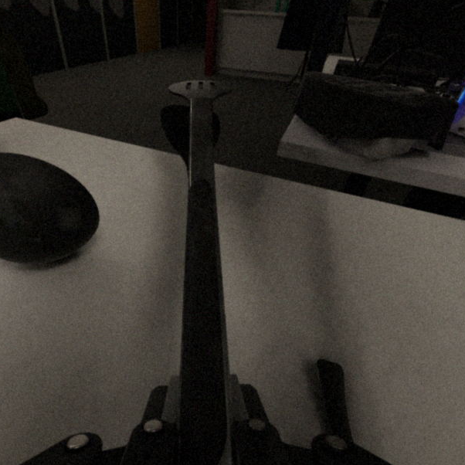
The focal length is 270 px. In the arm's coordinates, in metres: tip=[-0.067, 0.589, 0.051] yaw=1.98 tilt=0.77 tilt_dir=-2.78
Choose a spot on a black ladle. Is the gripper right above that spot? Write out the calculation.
Black ladle: at (28, 229)
Spot straight below the gripper: (201, 426)
Error right in the picture ≈ -0.109 m
Error up in the picture ≈ 0.081 m
Picture right, in the arm's axes = (cos(yaw), sin(yaw)) = (cos(1.98), sin(1.98)) = (-0.398, 0.917)
Picture up, in the arm's axes = (-sin(yaw), cos(yaw)) = (-0.917, -0.398)
Move = error right × picture right + error up × picture up = -0.109 × (-0.398, 0.917) + 0.081 × (-0.917, -0.398) = (-0.031, -0.132) m
Target = tip + move = (-0.067, 0.589) + (-0.031, -0.132) = (-0.098, 0.457) m
Distance to move = √((-0.031)² + (-0.132)²) = 0.136 m
Lined up (within 0.02 m)? 0.136 ≥ 0.02, so no
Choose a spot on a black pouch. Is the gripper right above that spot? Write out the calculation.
Black pouch: at (355, 112)
Spot straight below the gripper: (201, 426)
Error right in the picture ≈ 0.191 m
Error up in the picture ≈ 0.315 m
Picture right, in the arm's axes = (cos(yaw), sin(yaw)) = (cos(1.98), sin(1.98)) = (-0.398, 0.917)
Picture up, in the arm's axes = (-sin(yaw), cos(yaw)) = (-0.917, -0.398)
Move = error right × picture right + error up × picture up = 0.191 × (-0.398, 0.917) + 0.315 × (-0.917, -0.398) = (-0.365, 0.050) m
Target = tip + move = (-0.067, 0.589) + (-0.365, 0.050) = (-0.432, 0.639) m
Distance to move = √((-0.365)² + 0.050²) = 0.368 m
Lined up (within 0.02 m)? 0.368 ≥ 0.02, so no
